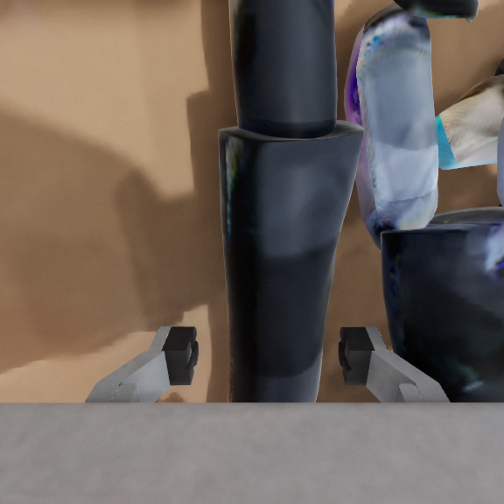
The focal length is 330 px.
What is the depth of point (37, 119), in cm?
10.7
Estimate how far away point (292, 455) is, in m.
0.08
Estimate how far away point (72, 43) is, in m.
0.10
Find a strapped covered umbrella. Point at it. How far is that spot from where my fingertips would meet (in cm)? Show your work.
Where the fingertips would meet: pixel (268, 337), depth ≈ 14.6 cm
Strapped covered umbrella: pixel (281, 257), depth ≈ 10.8 cm
Forward = object depth - fingertip depth = 10.8 - 14.6 = -3.8 cm
Right of the fingertips ≈ 0.4 cm
Down from the fingertips ≈ -3.5 cm
Total distance = sqrt(forward^2 + right^2 + down^2) = sqrt((-3.8)^2 + 0.4^2 + (-3.5)^2) = 5.2 cm
